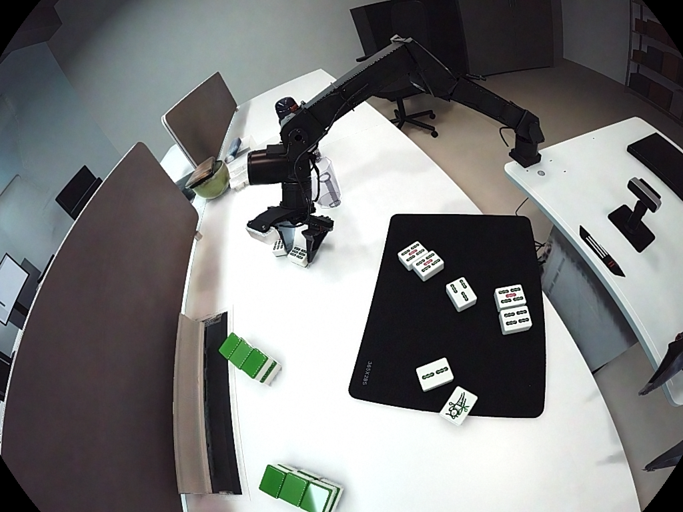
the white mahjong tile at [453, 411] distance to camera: 28.4 centimeters
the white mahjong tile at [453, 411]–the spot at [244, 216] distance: 69.4 centimeters
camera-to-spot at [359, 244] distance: 53.9 centimeters
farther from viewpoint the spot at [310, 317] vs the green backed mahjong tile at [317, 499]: the spot at [310, 317]
